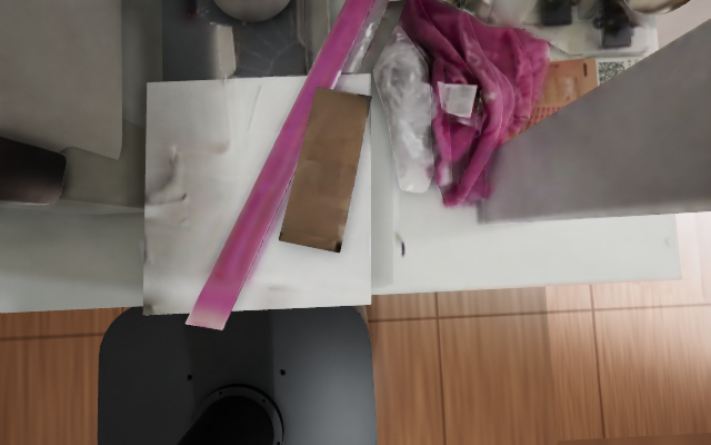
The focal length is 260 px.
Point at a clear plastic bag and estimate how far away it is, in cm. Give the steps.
Position in the image: (403, 111)
Opposite edges: (391, 33), (427, 188)
Size in the image = √((427 − 391)² + (188 − 33)²) = 159 px
Physical size ≈ 15.8 cm
Depth = focal length × physical size / size in the image = 260 × 15.8 / 159 = 25.8 cm
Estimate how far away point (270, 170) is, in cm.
22.6
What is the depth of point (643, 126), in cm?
12.5
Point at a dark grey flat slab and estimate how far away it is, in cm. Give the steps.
Position in the image: (193, 38)
Opposite edges: (162, 41), (306, 38)
Size in the image = √((306 − 162)² + (41 − 38)²) = 144 px
Physical size ≈ 13.2 cm
Depth = focal length × physical size / size in the image = 260 × 13.2 / 144 = 23.8 cm
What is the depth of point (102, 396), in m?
0.541
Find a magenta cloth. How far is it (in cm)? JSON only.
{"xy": [458, 49], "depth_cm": 26.5}
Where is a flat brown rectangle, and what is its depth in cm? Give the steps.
Position in the image: (336, 174)
Opposite edges: (309, 246), (341, 91)
Size in the image = √((341 − 309)² + (246 − 91)²) = 158 px
Physical size ≈ 13.7 cm
Depth = focal length × physical size / size in the image = 260 × 13.7 / 158 = 22.5 cm
